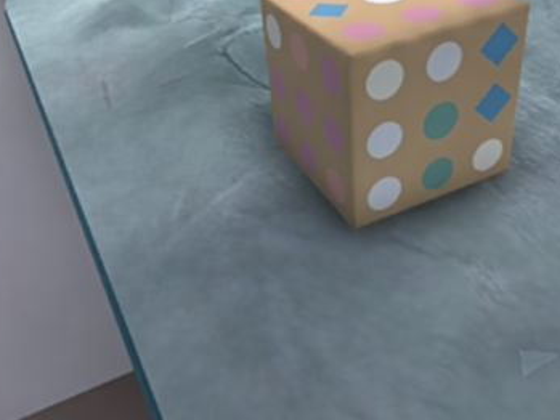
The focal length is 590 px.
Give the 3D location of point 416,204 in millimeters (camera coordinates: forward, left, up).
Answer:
(178, -40, 4)

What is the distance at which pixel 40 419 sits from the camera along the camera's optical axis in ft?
3.311

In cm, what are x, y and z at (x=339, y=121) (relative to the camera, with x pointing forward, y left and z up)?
(15.5, -1.6, 2.5)

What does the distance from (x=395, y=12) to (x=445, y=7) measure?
0.044ft

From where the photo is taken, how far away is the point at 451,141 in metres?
0.169

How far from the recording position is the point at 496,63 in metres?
0.159

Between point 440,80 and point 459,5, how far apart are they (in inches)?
0.85

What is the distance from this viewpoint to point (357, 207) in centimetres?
16.8

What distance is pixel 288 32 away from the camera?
166mm

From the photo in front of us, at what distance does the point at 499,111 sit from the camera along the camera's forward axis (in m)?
0.170

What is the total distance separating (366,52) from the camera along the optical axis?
13.9cm

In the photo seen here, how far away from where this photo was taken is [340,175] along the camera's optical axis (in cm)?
16.7

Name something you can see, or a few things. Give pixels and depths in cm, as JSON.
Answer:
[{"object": "dotted cube", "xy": [393, 119], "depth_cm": 15.5}]

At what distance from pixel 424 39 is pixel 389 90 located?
1.5 cm
